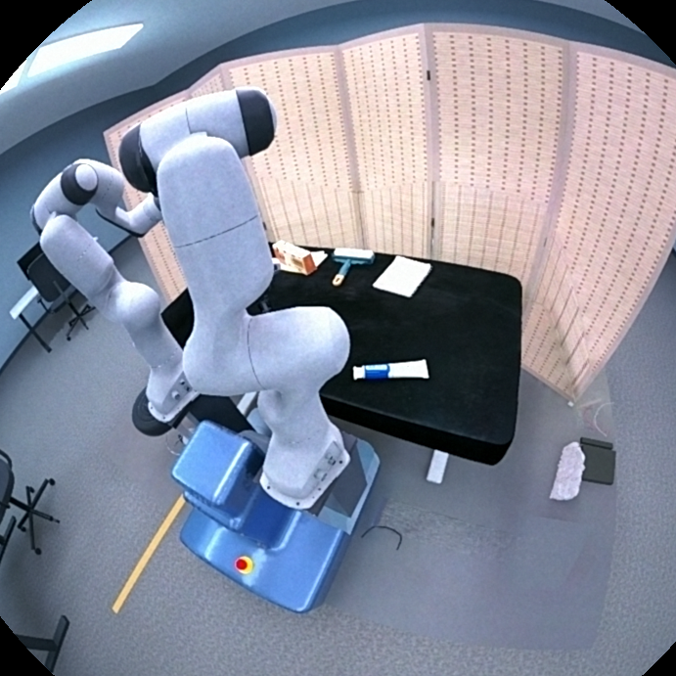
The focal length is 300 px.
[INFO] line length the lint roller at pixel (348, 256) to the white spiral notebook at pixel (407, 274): 25.5 cm.
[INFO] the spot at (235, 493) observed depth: 64.6 cm.
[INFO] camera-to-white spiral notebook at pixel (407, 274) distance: 109.0 cm.
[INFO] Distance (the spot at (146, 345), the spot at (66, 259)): 31.6 cm.
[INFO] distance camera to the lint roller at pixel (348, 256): 119.1 cm.
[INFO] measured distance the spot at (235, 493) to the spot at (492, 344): 81.6 cm.
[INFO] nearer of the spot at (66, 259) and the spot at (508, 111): The spot at (66, 259).
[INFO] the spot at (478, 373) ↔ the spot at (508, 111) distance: 94.1 cm.
